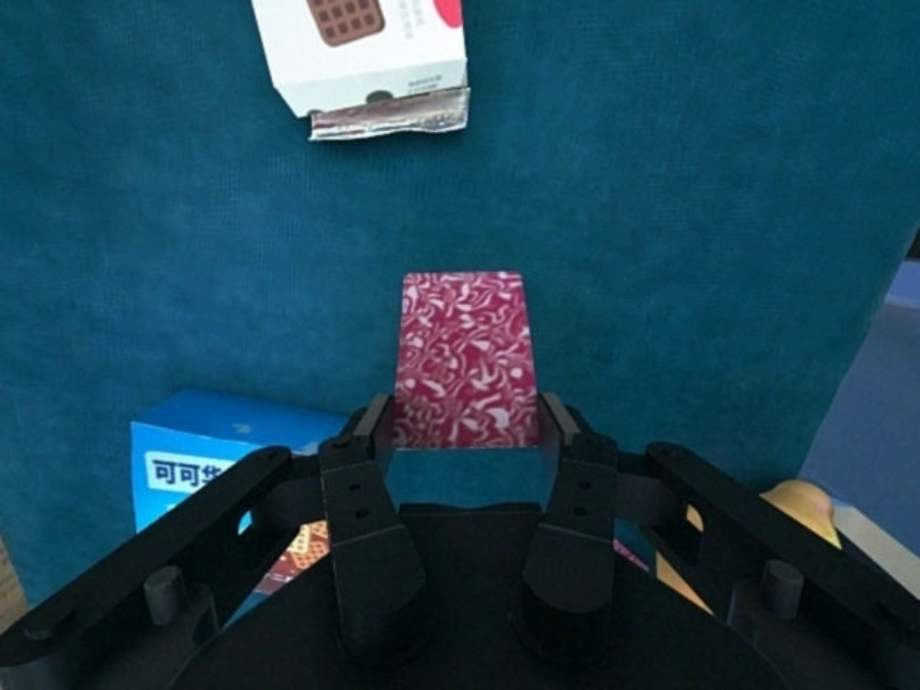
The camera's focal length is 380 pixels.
the playing card at pixel column 485, row 335 physical width:
0.057 m
the playing card at pixel column 485, row 335 camera range:
0.168 m
